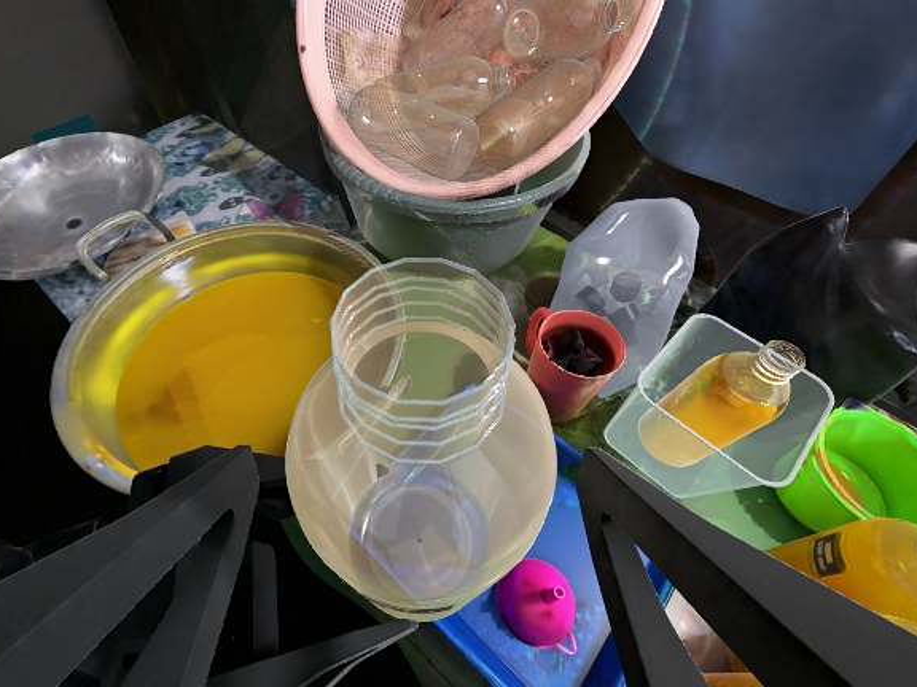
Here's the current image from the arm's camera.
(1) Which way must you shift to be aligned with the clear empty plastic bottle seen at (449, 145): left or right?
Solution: Right
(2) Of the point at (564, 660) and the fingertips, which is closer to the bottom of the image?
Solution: The point at (564, 660)
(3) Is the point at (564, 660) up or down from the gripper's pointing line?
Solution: Down
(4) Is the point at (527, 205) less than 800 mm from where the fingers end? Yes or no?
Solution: Yes
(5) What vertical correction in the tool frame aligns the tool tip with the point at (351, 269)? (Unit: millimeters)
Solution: Down 69 mm
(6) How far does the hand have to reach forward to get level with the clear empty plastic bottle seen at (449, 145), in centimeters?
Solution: 37.6 cm
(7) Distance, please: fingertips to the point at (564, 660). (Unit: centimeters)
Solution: 34.0 cm
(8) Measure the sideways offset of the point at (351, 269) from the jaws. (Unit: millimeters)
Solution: Left 69 mm
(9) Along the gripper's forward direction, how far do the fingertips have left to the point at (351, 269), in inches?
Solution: 13.0 in
